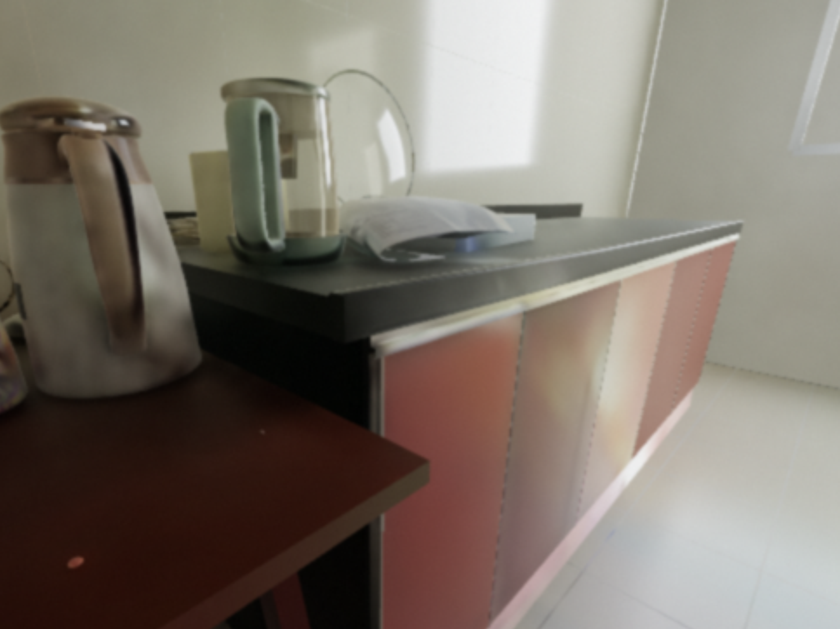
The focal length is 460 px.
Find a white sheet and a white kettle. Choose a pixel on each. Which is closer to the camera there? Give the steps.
White sheet: at (366, 225), depth ≈ 58.2 cm
White kettle: at (73, 322), depth ≈ 38.6 cm
Comparison: 38.6 < 58.2
Closer: white kettle
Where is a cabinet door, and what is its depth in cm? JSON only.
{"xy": [618, 435], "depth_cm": 113.9}
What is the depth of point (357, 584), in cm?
53.9
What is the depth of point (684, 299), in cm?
130.2
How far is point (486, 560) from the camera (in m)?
0.72
